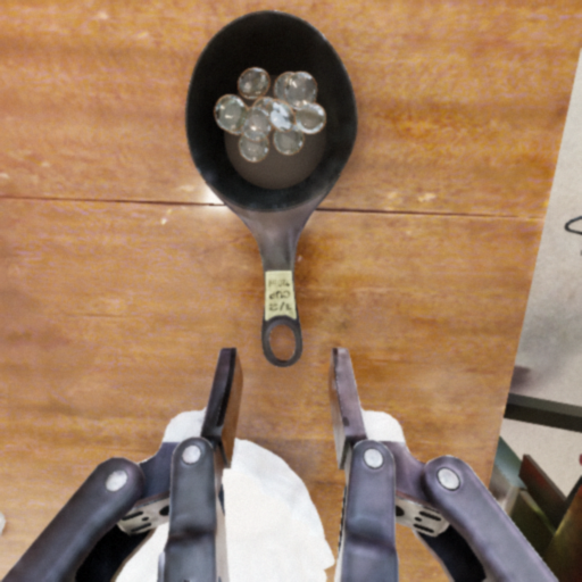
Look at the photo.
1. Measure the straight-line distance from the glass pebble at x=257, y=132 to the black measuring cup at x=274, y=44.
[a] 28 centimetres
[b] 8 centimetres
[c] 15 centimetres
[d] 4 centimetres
d
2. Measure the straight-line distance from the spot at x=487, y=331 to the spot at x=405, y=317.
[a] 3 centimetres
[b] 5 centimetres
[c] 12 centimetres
b
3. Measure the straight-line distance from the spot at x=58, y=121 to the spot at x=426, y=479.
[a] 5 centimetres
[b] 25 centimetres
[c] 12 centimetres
b
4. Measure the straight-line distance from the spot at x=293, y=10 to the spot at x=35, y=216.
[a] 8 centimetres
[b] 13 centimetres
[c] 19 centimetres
c
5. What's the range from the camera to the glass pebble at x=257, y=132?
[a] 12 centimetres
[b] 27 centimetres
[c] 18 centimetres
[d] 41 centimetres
c
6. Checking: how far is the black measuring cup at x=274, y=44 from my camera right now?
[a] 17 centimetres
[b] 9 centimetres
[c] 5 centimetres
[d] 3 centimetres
a
